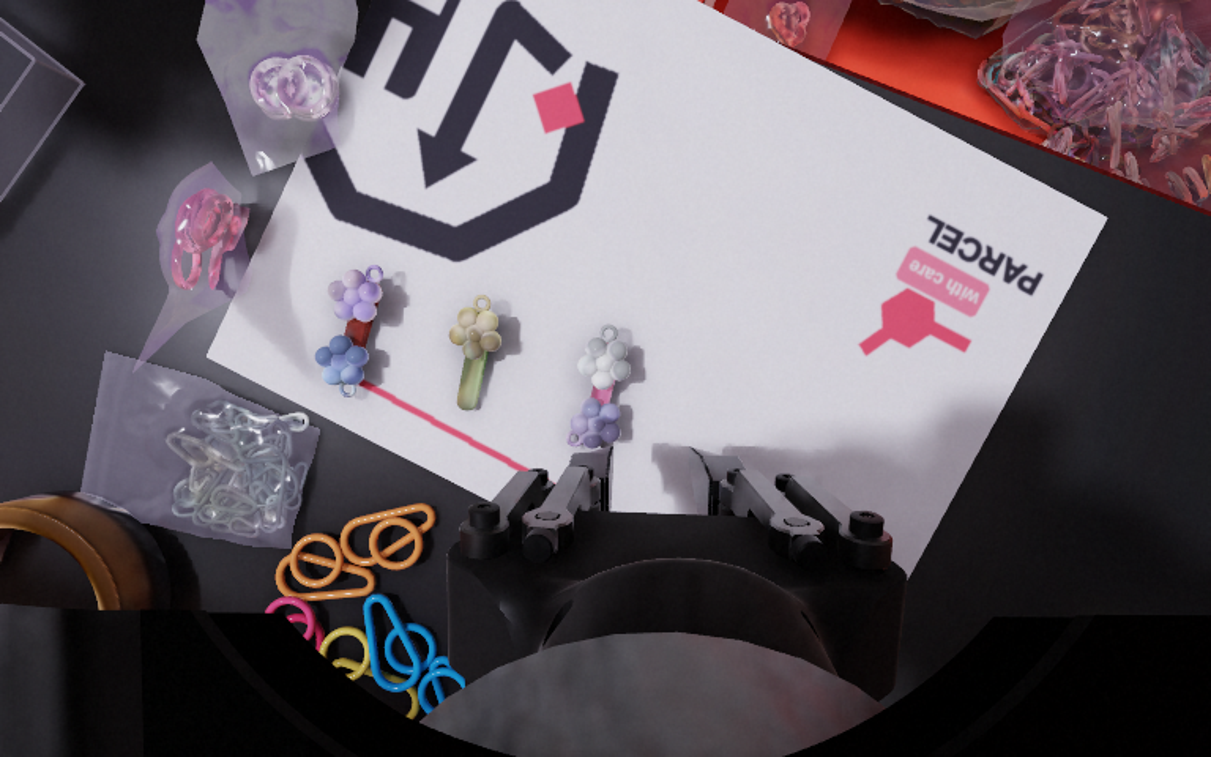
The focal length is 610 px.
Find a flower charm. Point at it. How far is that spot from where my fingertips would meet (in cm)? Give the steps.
Where the fingertips would meet: at (651, 455), depth ≈ 24.0 cm
Flower charm: at (596, 415), depth ≈ 26.1 cm
Forward = object depth − fingertip depth = 26.1 − 24.0 = 2.1 cm
Right of the fingertips ≈ -2.2 cm
Down from the fingertips ≈ -1.4 cm
Straight-line distance = √(forward² + right² + down²) = √(2.1² + (-2.2)² + (-1.4)²) = 3.3 cm
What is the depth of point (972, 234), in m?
0.269
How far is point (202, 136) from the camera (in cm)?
27.2
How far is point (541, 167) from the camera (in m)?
0.269
